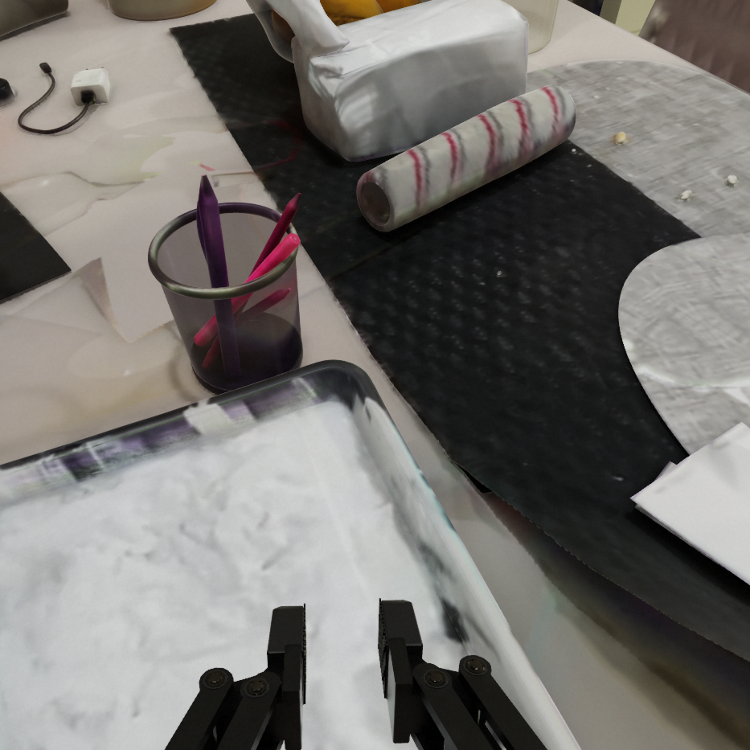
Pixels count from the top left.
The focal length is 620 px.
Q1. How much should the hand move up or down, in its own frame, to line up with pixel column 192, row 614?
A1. down 8.7 cm

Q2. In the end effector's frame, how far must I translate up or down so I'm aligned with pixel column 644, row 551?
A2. down 7.6 cm

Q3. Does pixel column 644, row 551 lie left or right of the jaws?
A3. right

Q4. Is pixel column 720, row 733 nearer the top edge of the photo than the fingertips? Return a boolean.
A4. false

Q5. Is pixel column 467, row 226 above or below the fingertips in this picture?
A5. above

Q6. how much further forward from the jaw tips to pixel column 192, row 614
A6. 10.8 cm

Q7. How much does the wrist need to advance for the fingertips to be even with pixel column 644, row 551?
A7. 13.6 cm

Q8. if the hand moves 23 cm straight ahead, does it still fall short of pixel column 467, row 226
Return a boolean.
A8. true

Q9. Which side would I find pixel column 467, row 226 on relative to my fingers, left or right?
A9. right

